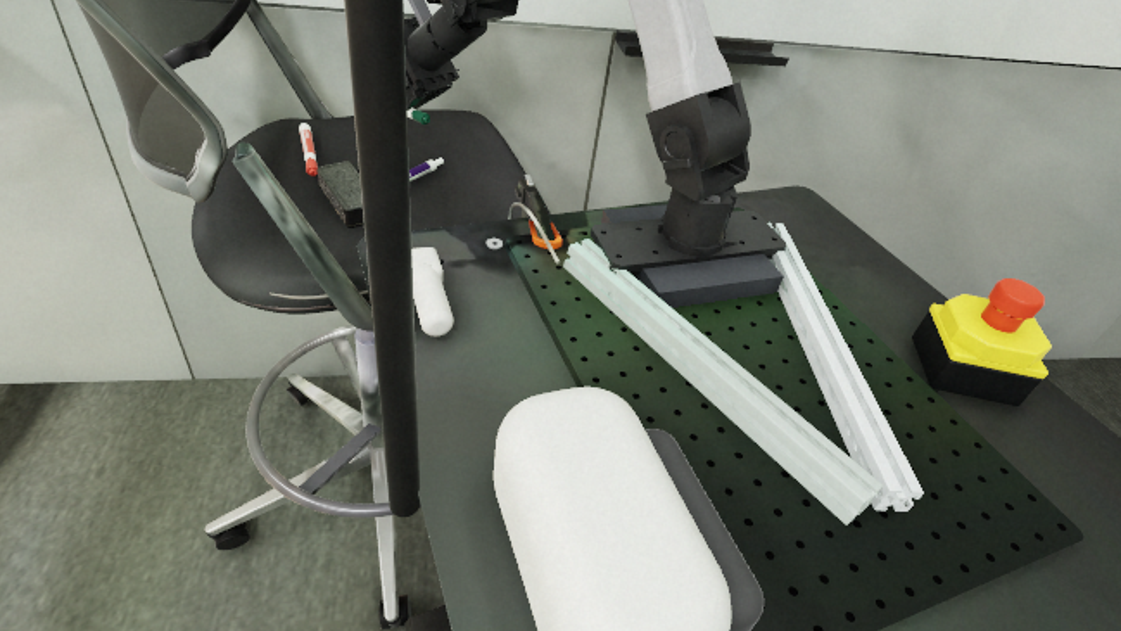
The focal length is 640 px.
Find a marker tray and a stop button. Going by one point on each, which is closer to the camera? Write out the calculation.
Marker tray: at (743, 54), depth ≈ 113.5 cm
Stop button: at (999, 356), depth ≈ 54.4 cm
Comparison: 54.4 < 113.5
Closer to the camera: stop button
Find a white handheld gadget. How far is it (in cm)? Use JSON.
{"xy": [424, 277], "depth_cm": 57.7}
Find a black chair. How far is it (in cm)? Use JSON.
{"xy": [270, 234], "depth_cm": 83.9}
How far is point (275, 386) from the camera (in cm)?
158.2
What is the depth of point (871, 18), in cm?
120.9
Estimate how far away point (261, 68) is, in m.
1.11
